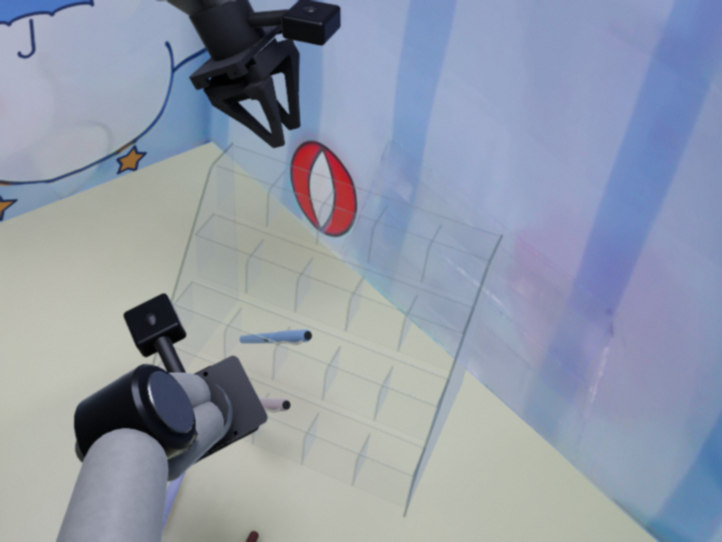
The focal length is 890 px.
distance from camera to the spot at <140, 329>? Reply in plain English.
Answer:
Estimated at 76.6 cm.
distance from camera to the clear acrylic display stand at pixel <358, 291>? Reply in plain English.
Answer:
Estimated at 96.8 cm.
distance from camera to the spot at <126, 478>? Reply in plain English.
Answer:
Estimated at 53.0 cm.
distance from camera to the spot at <153, 420>? Reply in plain English.
Answer:
Estimated at 57.7 cm.
distance from camera to the spot at <91, 406>? Reply in plain English.
Answer:
Estimated at 59.2 cm.
distance from camera to the spot at <176, 376>? Reply in plain English.
Answer:
Estimated at 69.8 cm.
